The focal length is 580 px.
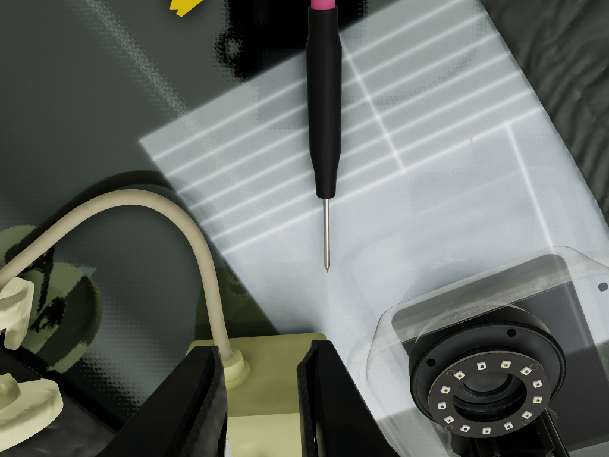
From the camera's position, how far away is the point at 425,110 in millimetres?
228

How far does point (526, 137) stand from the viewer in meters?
0.234

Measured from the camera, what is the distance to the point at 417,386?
276 mm

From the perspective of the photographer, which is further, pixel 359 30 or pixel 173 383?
pixel 359 30

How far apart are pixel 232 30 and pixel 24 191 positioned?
0.116 metres

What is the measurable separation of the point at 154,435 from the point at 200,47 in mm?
173

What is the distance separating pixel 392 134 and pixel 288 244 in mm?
69

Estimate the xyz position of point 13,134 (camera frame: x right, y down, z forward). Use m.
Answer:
(-0.118, -0.038, 0.234)

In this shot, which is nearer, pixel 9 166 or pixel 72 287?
pixel 9 166

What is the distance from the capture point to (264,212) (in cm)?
25.3

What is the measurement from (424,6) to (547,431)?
0.709 ft

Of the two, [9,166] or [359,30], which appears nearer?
[359,30]

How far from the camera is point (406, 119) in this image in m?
0.230

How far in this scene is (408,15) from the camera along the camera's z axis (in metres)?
0.210

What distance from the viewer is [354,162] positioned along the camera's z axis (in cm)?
24.0

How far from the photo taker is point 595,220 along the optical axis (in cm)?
25.5

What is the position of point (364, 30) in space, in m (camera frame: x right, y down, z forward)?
(0.022, -0.073, 0.212)
